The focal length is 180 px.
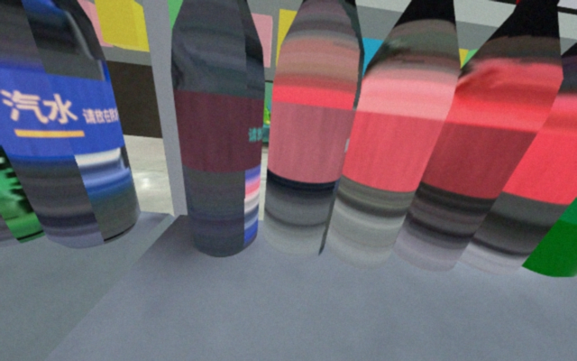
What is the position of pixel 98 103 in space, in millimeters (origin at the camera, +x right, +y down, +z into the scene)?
(-207, -84, 199)

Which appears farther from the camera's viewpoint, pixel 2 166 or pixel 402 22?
pixel 2 166

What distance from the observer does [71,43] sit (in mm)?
172

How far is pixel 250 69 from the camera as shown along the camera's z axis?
171 millimetres

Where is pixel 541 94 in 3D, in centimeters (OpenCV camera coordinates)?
(23.0, -7.8, 16.7)

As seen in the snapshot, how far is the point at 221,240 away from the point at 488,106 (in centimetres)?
31.8

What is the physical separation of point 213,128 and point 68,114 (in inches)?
5.78

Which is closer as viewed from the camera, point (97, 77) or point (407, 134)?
point (407, 134)

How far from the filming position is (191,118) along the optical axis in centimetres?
17.2

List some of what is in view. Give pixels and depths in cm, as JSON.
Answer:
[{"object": "dark cola bottle", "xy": [224, 50], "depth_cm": 15.4}]

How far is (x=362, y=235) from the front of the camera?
0.22 meters

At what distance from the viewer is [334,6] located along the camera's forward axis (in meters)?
0.15

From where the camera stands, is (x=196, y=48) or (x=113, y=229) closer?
(x=196, y=48)

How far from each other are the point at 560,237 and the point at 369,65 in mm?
362

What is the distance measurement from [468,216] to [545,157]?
4.10 inches

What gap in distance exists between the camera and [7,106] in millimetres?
161

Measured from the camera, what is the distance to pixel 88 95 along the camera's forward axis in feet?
0.62

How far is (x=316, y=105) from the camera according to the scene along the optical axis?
0.16 metres
